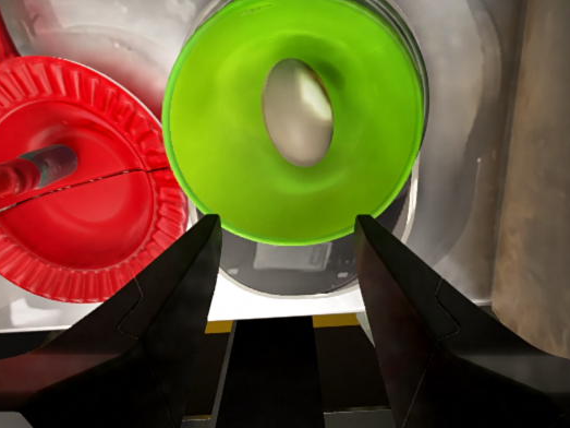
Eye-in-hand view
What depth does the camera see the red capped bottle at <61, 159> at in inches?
9.2
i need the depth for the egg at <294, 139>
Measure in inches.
6.7
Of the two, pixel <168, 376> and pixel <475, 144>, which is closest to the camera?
pixel <168, 376>
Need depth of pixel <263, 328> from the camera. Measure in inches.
24.2
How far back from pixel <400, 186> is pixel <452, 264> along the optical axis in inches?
5.3
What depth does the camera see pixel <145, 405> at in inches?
2.6
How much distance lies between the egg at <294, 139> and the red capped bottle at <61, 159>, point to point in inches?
6.5
